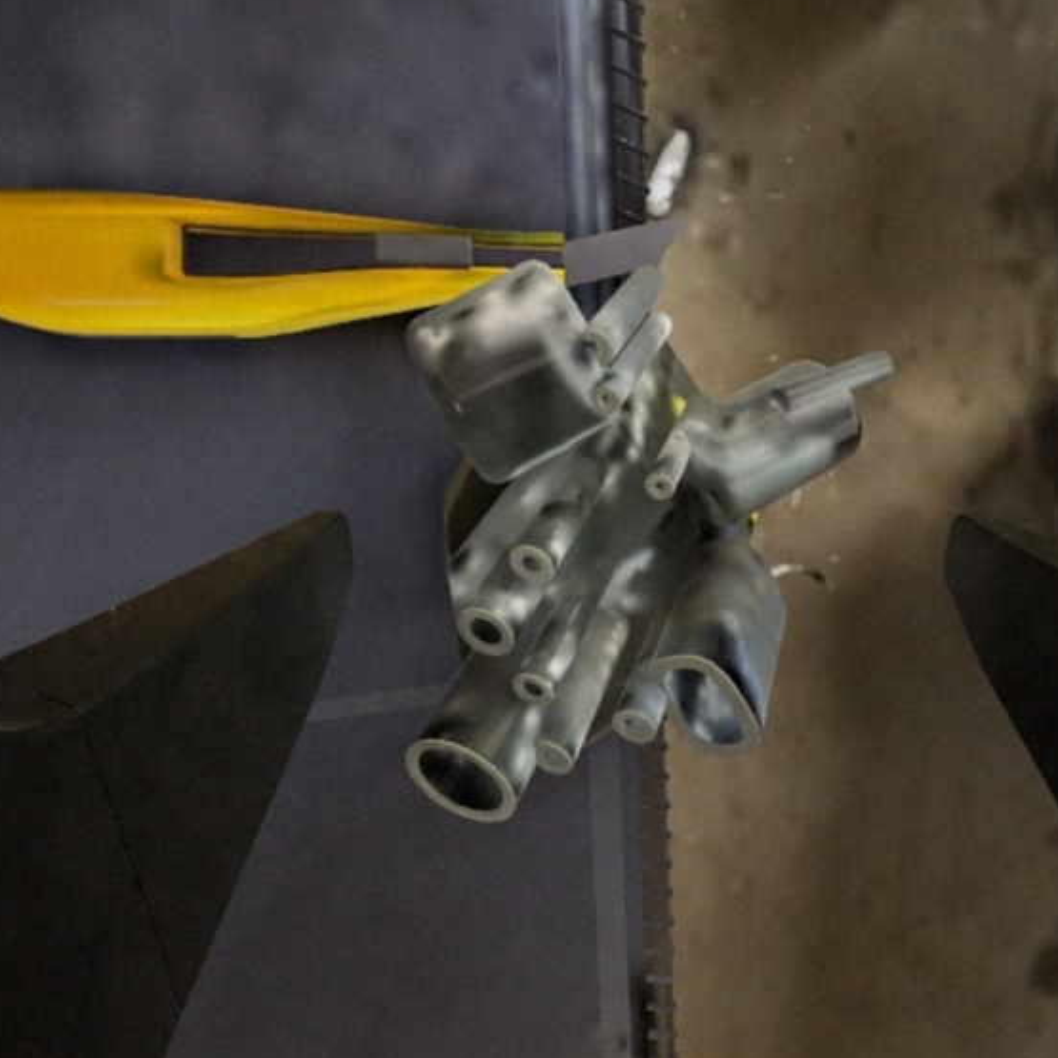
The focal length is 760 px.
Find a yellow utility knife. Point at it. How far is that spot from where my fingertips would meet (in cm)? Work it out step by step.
Where the fingertips would meet: pixel (650, 547), depth ≈ 11.1 cm
Yellow utility knife: pixel (183, 277), depth ≈ 13.2 cm
Ahead = object depth - fingertip depth = 13.2 - 11.1 = 2.1 cm
Right of the fingertips ≈ -7.9 cm
Down from the fingertips ≈ -4.4 cm
Total distance = √(ahead² + right² + down²) = √(2.1² + (-7.9)² + (-4.4)²) = 9.3 cm
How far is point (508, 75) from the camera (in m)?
0.156
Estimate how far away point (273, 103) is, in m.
0.147
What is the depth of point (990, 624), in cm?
9.9
